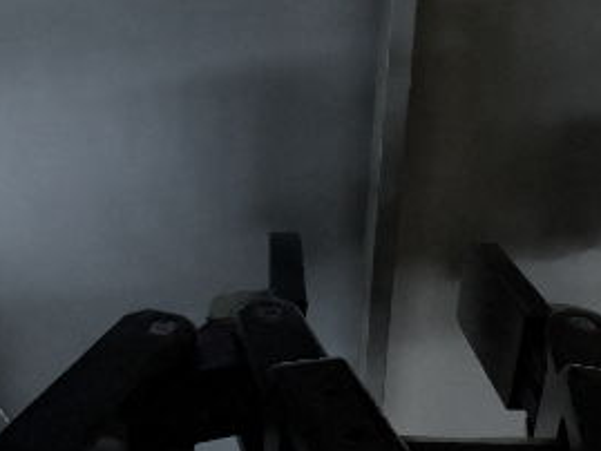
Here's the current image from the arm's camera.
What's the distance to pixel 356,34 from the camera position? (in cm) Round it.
Its depth is about 17cm.

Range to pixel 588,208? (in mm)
That's 186mm.

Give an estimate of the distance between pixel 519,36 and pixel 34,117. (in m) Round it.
~0.12m

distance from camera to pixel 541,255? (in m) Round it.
Roughly 0.19m from the viewpoint.

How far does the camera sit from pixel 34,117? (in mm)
172mm.

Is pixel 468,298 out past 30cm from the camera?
no

